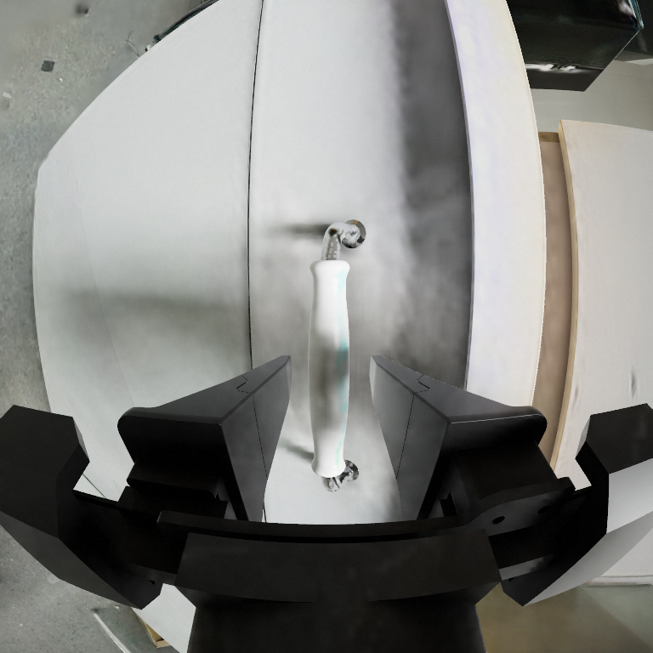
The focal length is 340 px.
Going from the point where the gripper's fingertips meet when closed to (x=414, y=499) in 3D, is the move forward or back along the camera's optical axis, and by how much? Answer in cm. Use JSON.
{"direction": "back", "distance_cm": 5.6}

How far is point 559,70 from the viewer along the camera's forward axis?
1.341 ft

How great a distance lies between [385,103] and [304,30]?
85 mm

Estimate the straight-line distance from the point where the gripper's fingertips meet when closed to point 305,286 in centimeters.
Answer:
5.3

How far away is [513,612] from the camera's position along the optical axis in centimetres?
53.1

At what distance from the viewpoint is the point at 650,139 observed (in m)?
0.153

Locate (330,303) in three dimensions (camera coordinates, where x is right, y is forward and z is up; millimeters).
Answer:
(2, 137, 9)

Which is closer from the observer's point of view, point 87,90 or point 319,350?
point 319,350

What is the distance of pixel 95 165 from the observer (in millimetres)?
294

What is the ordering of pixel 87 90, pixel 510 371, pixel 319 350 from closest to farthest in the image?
1. pixel 510 371
2. pixel 319 350
3. pixel 87 90

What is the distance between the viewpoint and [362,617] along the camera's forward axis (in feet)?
0.108

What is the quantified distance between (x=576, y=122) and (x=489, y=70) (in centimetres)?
17.6

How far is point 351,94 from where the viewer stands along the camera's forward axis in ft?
0.482

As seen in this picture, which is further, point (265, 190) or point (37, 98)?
point (37, 98)

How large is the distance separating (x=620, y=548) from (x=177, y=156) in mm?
317

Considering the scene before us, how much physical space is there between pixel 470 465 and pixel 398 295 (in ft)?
0.324

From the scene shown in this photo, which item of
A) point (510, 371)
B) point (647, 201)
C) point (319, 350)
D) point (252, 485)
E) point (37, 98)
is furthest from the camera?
point (37, 98)

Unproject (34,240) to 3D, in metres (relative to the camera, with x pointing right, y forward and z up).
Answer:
(-0.566, 0.464, 0.167)

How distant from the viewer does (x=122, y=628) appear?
675mm

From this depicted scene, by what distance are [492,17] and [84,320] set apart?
46.6 centimetres

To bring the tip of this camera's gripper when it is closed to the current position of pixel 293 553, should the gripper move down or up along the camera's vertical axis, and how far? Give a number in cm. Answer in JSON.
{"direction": "down", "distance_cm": 1.8}

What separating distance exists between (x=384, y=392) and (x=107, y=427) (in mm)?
396

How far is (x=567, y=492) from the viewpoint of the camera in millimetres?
53

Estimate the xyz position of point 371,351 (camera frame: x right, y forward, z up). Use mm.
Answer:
(22, 164, -12)

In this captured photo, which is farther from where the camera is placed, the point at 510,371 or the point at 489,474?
the point at 510,371

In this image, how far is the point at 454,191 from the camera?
5.23 inches

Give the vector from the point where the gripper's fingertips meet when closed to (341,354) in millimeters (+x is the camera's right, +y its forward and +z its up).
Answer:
(4, -1, 4)
